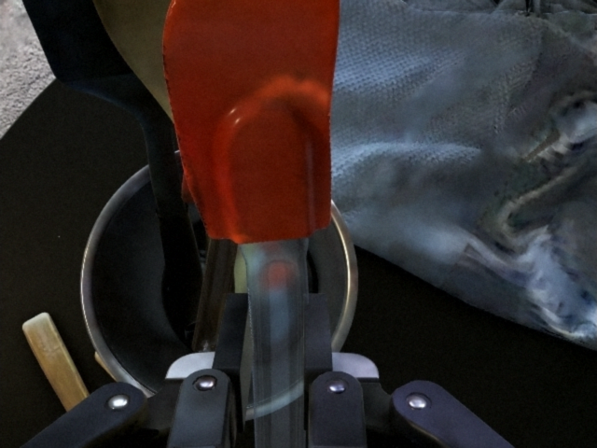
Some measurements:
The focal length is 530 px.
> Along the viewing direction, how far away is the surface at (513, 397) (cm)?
Approximately 42.3 centimeters.
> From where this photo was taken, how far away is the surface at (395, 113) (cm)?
Somewhere near 44.1 centimeters.
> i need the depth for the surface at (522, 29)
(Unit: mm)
That's 444 millimeters.
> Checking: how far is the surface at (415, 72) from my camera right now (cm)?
Approximately 44.5 centimeters.
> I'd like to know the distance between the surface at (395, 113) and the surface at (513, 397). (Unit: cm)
Best guess: 24.9 centimeters.
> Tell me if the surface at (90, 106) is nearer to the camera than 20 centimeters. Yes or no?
no
